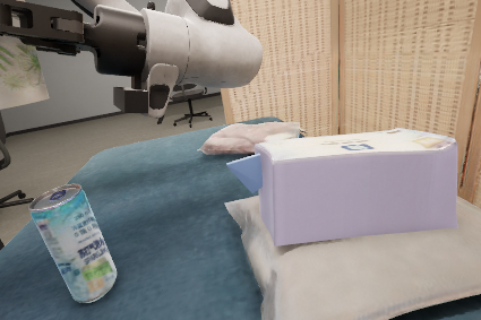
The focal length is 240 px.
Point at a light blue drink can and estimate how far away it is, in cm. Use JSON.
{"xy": [93, 268], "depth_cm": 30.0}
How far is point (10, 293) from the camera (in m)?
0.346
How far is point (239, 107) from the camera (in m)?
0.995
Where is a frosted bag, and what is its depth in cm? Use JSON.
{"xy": [245, 144], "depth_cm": 65.0}
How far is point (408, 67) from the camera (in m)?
0.702
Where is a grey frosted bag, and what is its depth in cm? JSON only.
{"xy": [366, 271], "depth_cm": 24.1}
